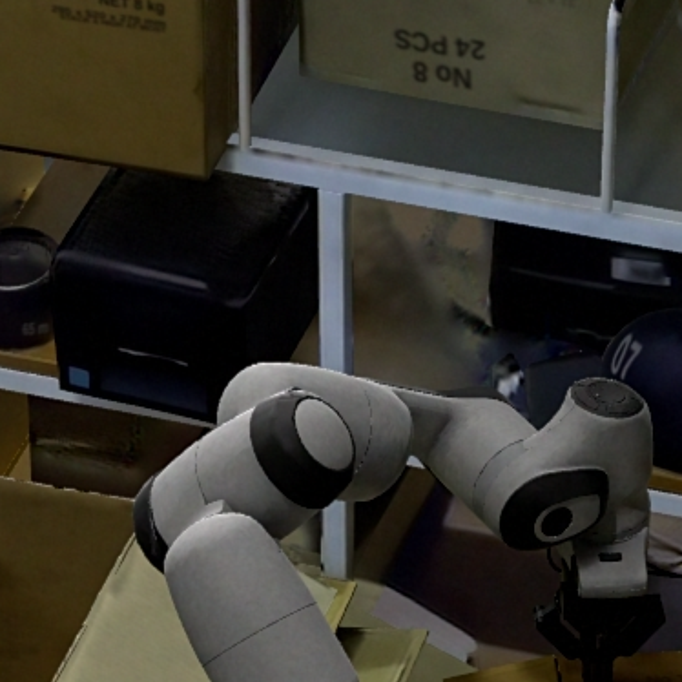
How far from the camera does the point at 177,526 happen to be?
392.5cm

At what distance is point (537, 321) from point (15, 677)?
2.094 ft

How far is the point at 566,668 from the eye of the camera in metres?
4.490

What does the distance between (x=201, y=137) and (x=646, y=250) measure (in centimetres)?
49.9

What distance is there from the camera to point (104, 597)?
4298 mm

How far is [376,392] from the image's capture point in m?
4.071

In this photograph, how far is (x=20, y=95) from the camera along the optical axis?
4402mm

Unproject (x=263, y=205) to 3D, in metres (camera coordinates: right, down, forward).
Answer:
(-0.077, -0.135, 4.604)

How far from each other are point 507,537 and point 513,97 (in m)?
0.495

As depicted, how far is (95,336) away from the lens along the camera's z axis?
4573 mm

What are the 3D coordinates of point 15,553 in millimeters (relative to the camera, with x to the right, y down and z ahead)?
(-317, 207, 4498)

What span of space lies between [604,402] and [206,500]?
486 millimetres

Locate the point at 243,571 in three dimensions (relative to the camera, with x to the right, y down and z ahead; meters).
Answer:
(-0.081, 0.191, 3.831)

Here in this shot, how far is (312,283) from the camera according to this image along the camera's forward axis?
4.691 m

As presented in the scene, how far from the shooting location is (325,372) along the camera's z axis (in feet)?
13.265

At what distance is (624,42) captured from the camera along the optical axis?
4459 millimetres
